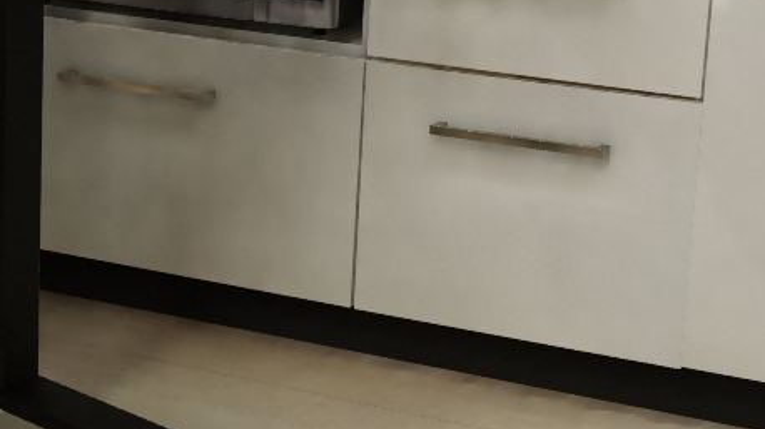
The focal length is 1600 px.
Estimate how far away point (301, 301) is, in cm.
230.1
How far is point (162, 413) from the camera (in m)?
2.015
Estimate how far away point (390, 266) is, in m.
2.156
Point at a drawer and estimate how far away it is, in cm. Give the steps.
Pixel: (234, 139)
Edges: (183, 275), (215, 38)
Size in pixels = √((215 - 183)² + (275 - 38)²) = 239 px
Actual size ≈ 34.4 cm
Depth = focal length · actual size / size in pixels = 1600 · 34.4 / 239 = 230.3 cm
